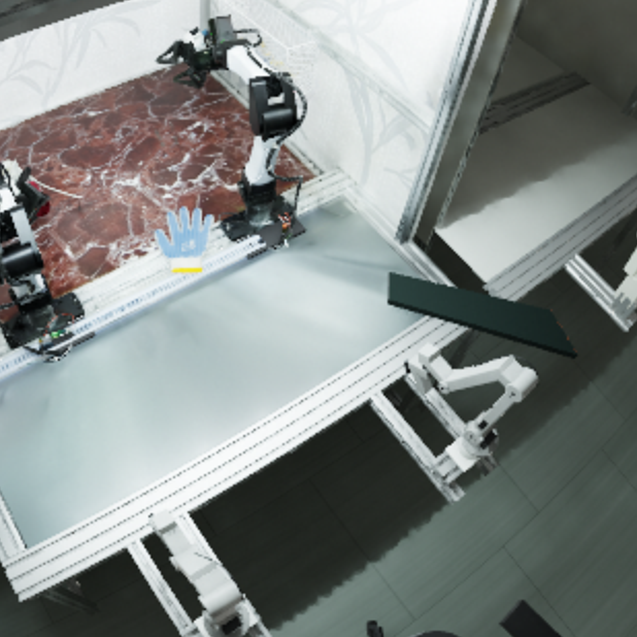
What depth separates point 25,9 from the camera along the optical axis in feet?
1.66

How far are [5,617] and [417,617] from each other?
1.30 m

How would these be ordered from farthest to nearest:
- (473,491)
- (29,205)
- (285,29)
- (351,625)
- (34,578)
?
(473,491) > (351,625) > (285,29) > (29,205) > (34,578)

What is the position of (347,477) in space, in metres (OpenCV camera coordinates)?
(0.104, 0.540, 2.016)

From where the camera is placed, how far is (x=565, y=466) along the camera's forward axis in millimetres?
2138

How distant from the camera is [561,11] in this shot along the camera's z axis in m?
2.15

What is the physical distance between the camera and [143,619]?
1657 millimetres

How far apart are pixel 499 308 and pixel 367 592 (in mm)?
998

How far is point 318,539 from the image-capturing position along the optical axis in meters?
1.89

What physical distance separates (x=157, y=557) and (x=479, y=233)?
1382 millimetres

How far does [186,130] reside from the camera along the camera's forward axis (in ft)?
5.66

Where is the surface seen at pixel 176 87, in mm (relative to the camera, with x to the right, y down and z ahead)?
(-457, -753, 1833)

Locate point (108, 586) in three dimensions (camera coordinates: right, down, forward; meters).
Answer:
(-0.635, 0.854, 1.692)

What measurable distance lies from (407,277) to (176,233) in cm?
59.6

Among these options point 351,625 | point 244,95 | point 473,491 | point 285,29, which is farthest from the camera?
point 473,491

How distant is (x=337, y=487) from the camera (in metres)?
1.99

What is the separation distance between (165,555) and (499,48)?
169.6 centimetres

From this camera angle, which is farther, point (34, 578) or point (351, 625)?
point (351, 625)

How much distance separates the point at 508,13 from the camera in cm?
108.7

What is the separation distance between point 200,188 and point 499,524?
1498 millimetres

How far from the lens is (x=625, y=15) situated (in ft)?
6.35

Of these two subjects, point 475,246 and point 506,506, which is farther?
point 506,506

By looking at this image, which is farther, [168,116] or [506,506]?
[506,506]
